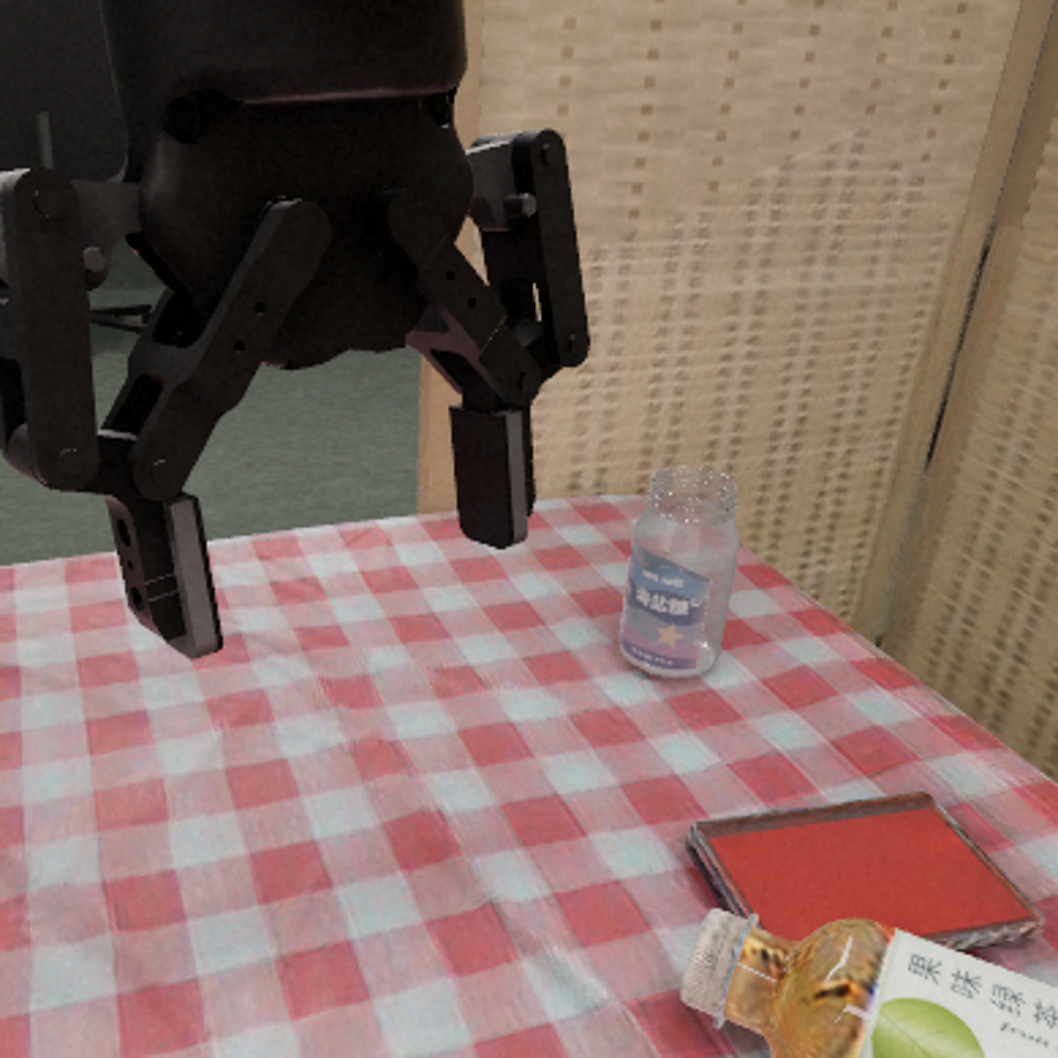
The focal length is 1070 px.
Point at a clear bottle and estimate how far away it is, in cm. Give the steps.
Location: (664, 618)
Opposite edges: (667, 676), (695, 468)
Apparent span = sqrt((695 - 667)^2 + (676 - 468)^2) = 210 px
Physical span: about 11.7 cm
Depth = focal length * physical span / apparent span = 1070 * 11.7 / 210 = 59.6 cm
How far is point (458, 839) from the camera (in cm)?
48.4
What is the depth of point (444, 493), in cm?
80.3
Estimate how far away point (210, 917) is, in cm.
44.2
